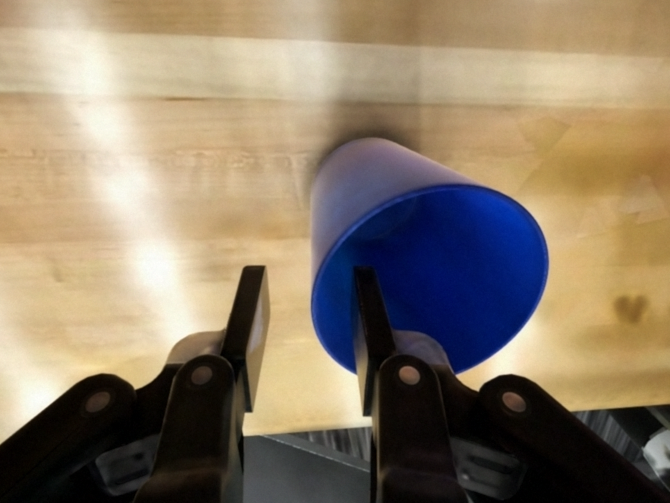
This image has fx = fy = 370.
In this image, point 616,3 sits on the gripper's right.
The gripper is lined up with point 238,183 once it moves 39 mm to the left and 1 mm up.
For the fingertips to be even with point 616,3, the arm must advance 109 mm.
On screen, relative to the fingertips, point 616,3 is higher.
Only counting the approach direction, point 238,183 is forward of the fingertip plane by 87 mm.
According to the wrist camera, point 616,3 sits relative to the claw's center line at 85 mm up.
